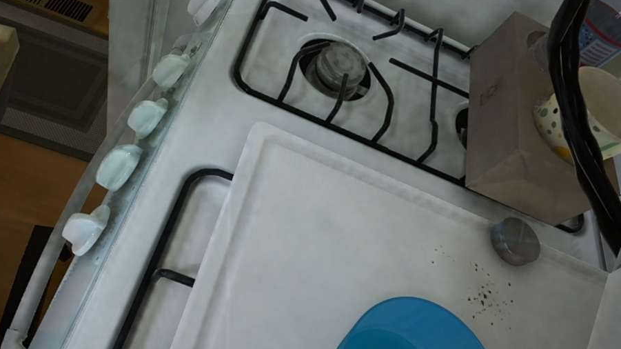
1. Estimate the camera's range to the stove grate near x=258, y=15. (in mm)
521
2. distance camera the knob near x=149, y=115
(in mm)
464
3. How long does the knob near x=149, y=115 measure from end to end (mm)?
48
